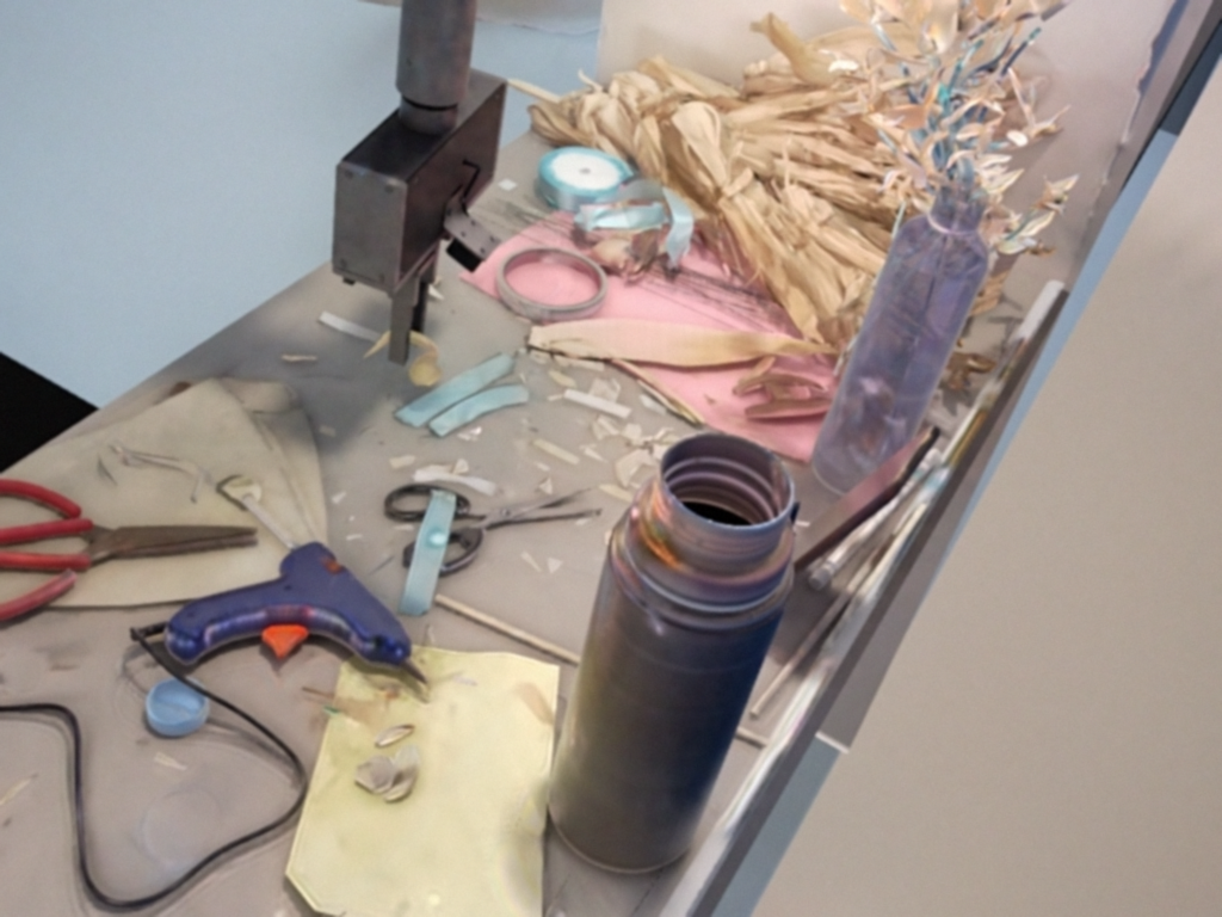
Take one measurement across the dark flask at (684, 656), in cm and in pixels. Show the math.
Actual span ~ 8.2 cm
Opposite edges: (589, 619), (755, 684)
Apparent span = sqrt((755 - 589)**2 + (684 - 619)**2) = 178 px
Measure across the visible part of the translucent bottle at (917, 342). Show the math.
Actual span ~ 6.2 cm
Opposite edges: (862, 320), (950, 355)
Apparent span = sqrt((950 - 862)**2 + (355 - 320)**2) = 95 px
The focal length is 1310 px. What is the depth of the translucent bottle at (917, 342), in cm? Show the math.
Distance = focal length * actual span / apparent span = 1310 * 6.2 / 95 = 85.5 cm
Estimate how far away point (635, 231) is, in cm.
113.1
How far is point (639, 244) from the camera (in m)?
1.141
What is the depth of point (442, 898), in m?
0.658
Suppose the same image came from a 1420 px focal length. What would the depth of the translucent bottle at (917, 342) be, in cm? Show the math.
Distance = focal length * actual span / apparent span = 1420 * 6.2 / 95 = 92.7 cm
